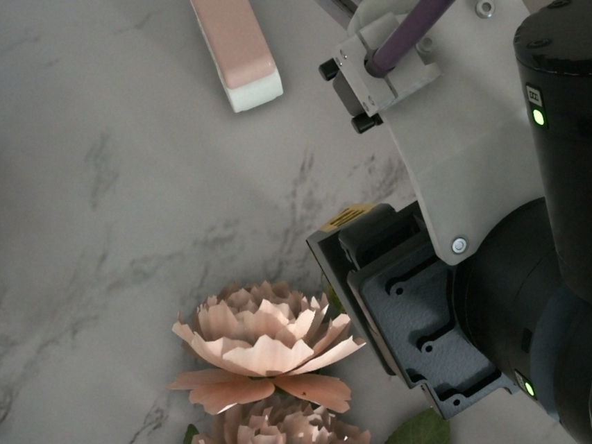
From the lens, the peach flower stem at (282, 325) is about 16.2 in away.
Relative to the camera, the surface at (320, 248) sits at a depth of 13.2 in.
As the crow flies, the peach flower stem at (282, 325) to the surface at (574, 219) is 8.5 in.
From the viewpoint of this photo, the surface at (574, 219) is 8.2 in away.
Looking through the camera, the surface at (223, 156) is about 19.6 in away.
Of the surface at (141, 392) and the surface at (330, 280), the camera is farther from the surface at (141, 392).
